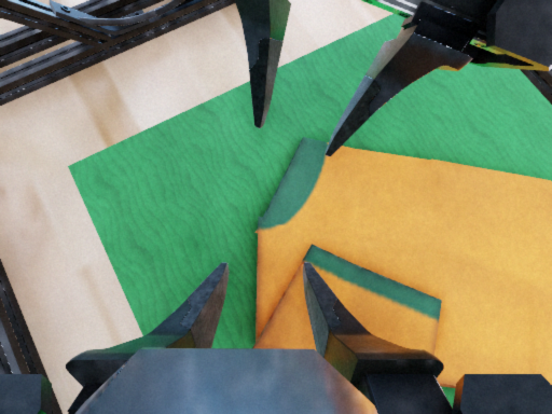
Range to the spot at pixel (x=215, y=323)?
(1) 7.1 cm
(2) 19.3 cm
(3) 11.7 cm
(3)
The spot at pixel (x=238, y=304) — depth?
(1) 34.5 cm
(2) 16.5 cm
(2)
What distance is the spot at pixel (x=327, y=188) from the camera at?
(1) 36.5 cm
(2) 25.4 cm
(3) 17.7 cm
(3)
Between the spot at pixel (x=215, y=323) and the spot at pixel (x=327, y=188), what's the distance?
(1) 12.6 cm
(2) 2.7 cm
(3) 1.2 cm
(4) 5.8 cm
(1)
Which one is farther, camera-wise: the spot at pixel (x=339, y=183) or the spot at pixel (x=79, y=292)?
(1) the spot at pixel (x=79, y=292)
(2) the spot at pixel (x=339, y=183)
(1)
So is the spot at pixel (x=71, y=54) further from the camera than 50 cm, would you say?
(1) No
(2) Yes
(1)
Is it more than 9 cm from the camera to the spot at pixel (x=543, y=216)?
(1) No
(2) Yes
(2)
